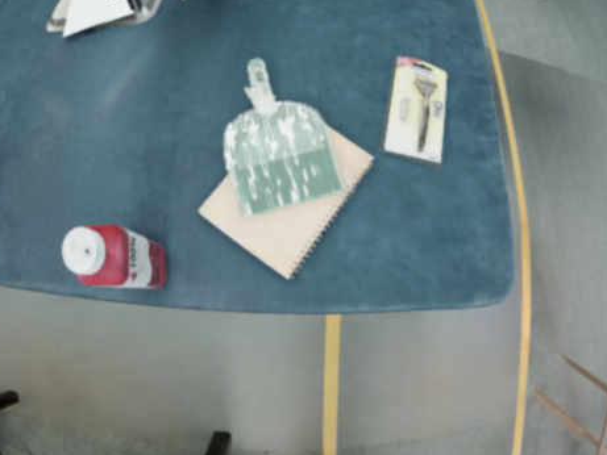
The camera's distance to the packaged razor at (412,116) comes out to 524 mm.
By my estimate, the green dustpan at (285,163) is 464 mm from the camera.
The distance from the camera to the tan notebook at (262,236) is 467 mm.
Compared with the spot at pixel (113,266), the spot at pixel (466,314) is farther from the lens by 922 mm.
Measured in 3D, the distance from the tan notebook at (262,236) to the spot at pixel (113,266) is 204 mm.
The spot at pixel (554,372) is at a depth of 1208 mm.
